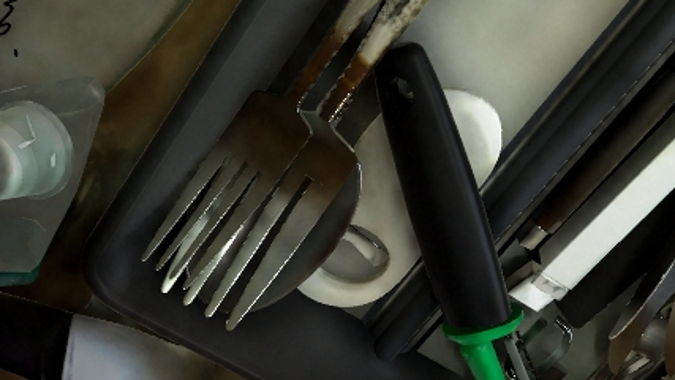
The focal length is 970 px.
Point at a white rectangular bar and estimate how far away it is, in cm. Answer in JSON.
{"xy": [661, 167], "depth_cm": 33.6}
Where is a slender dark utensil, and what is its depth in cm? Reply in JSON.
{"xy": [535, 230], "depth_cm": 35.6}
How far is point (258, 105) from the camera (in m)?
0.332
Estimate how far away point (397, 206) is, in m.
0.360
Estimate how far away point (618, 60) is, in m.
0.328
